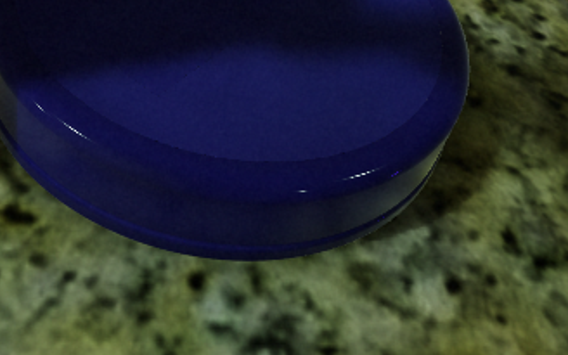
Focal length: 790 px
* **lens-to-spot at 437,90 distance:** 17 centimetres
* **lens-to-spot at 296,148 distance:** 15 centimetres
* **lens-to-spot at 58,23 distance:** 16 centimetres
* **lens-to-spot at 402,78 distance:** 17 centimetres
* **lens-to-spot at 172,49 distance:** 16 centimetres
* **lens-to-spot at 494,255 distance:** 18 centimetres
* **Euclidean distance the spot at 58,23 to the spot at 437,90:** 8 centimetres
